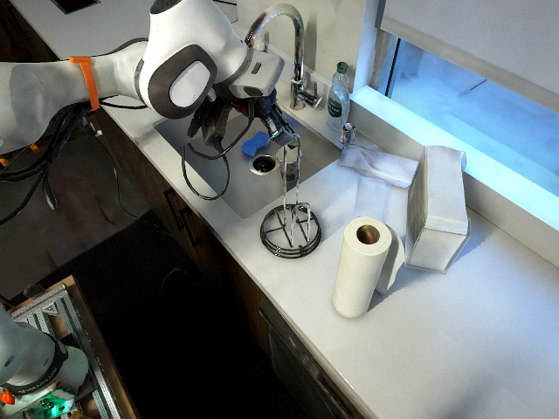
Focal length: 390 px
**Question:** Compute the depth of the white paper towel roll at [376, 251] in camera coordinates.
**Answer:** 0.69 m

**Question:** Depth-wise, how much farther is pixel [148, 149] than pixel [389, 331]?
**Answer:** 0.38 m

**Question:** Roughly how far is pixel [205, 319] from the black wire paper towel stand at [277, 209] in the actual scene?
**Answer:** 0.94 m

